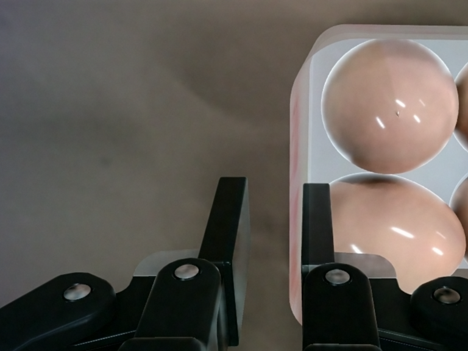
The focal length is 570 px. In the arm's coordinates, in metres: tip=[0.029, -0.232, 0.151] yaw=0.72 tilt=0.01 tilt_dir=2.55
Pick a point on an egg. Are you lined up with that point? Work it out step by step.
Egg: at (372, 105)
Spot straight below the gripper: (284, 132)
Offset right in the image ≈ 0.024 m
Offset up in the image ≈ 0.028 m
Image right, in the arm's axes = (cos(yaw), sin(yaw)) = (cos(0.72), sin(0.72)) = (0.752, 0.659)
Image up, in the arm's axes = (-sin(yaw), cos(yaw)) = (-0.659, 0.752)
Move = offset right × image right + offset up × image up = 0.024 × (0.752, 0.659) + 0.028 × (-0.659, 0.752) = (0.000, 0.037) m
New position = tip + move = (0.029, -0.232) + (0.000, 0.037) = (0.029, -0.195) m
Distance to move = √(0.000² + 0.037²) = 0.037 m
Lined up (within 0.02 m)? 0.037 ≥ 0.02, so no
